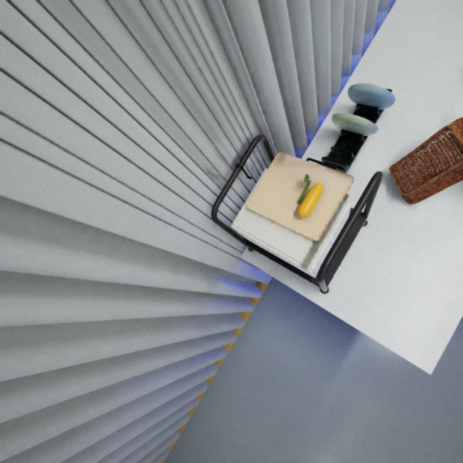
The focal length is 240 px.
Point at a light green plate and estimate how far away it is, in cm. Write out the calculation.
Pixel: (345, 121)
Endpoints: (332, 117), (378, 130)
Size in pixels = sqrt((378 - 332)^2 + (130 - 117)^2) = 48 px
Real size: about 18.8 cm
Distance = focal length * real size / size in pixels = 240 * 18.8 / 48 = 94.0 cm
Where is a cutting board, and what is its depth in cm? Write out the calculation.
Pixel: (290, 181)
Endpoints: (265, 173), (336, 211)
Size in pixels = sqrt((336 - 265)^2 + (211 - 173)^2) = 81 px
Real size: about 27.2 cm
Distance = focal length * real size / size in pixels = 240 * 27.2 / 81 = 80.6 cm
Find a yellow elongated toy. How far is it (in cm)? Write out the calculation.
Pixel: (310, 204)
Endpoints: (300, 216), (321, 183)
Size in pixels = sqrt((321 - 300)^2 + (216 - 183)^2) = 39 px
Real size: about 12.3 cm
Distance = focal length * real size / size in pixels = 240 * 12.3 / 39 = 75.7 cm
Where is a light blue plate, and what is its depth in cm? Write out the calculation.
Pixel: (377, 100)
Endpoints: (348, 90), (394, 101)
Size in pixels = sqrt((394 - 348)^2 + (101 - 90)^2) = 47 px
Real size: about 18.8 cm
Distance = focal length * real size / size in pixels = 240 * 18.8 / 47 = 96.0 cm
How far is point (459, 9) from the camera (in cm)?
110.8
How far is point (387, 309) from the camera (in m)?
0.903
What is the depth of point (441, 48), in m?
1.090
